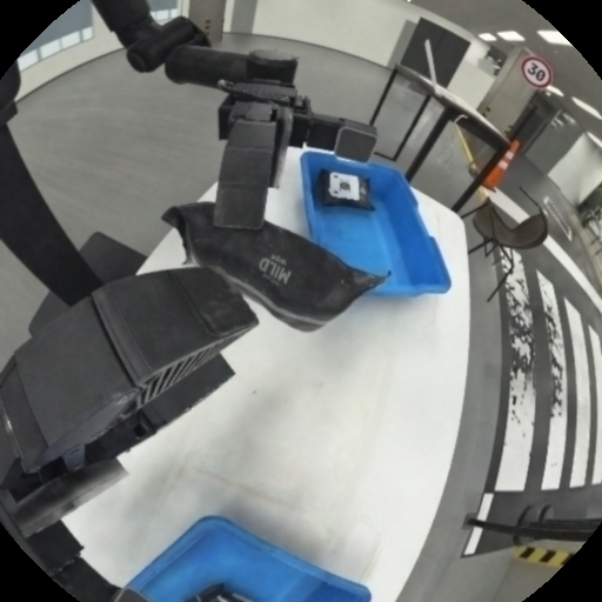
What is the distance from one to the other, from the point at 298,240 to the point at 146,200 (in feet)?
5.504

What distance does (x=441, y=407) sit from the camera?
361mm

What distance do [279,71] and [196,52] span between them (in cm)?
17.0

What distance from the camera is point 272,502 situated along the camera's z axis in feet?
0.846

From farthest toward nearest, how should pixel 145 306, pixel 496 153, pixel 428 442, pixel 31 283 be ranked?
pixel 31 283 → pixel 496 153 → pixel 428 442 → pixel 145 306

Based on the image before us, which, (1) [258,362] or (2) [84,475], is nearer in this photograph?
(2) [84,475]

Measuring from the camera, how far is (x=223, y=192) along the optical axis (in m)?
0.116

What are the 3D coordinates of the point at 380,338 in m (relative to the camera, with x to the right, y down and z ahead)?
(0.127, 0.059, 0.395)

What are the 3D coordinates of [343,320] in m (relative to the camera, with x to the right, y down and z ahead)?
(0.067, 0.030, 0.396)

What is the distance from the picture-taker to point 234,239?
126 mm

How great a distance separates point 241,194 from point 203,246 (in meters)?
0.033

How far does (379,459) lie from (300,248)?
329 millimetres

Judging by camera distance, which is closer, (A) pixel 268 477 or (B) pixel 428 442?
(A) pixel 268 477

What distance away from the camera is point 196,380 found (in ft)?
0.518

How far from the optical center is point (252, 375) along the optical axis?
13.01 inches

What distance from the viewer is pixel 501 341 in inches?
56.46

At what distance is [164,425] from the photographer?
0.138m
